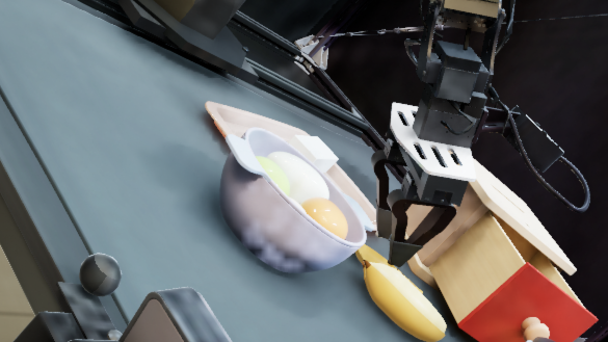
**How far away does the spot at <245, 68> sit from the point where this was shot (meters)?**
Looks like 0.880 m.

**Give me the range from the camera to the toy banana at <417, 298>. Use meters.**
Its depth is about 0.683 m.

**Camera distance of the spot at <278, 332> (meters)?**
Somewhere near 0.523 m.

**What's the camera's distance to the spot at <280, 72> (meters)?**
1.135 m or so.

